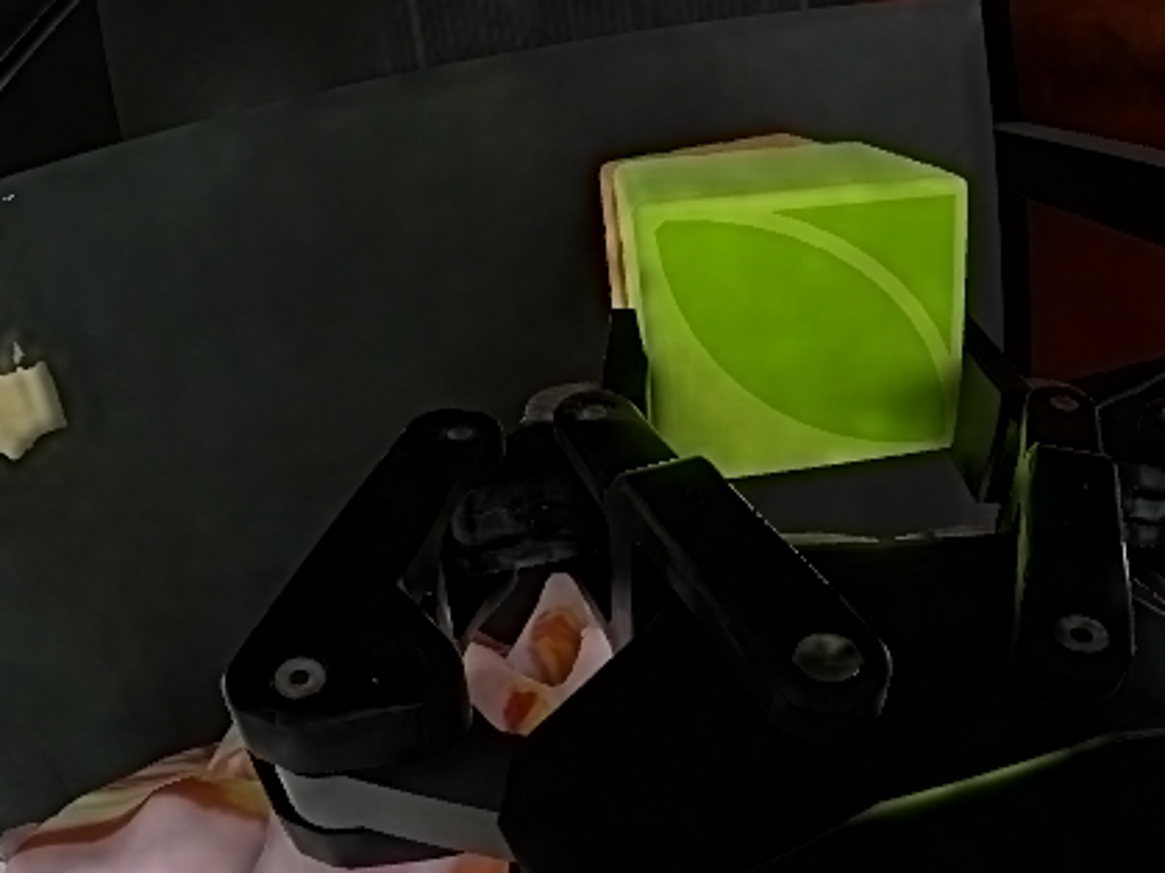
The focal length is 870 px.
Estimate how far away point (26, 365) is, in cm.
24.6
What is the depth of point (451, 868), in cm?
13.6
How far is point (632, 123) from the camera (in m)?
0.25
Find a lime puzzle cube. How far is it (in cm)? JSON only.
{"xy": [782, 262], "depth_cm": 13.6}
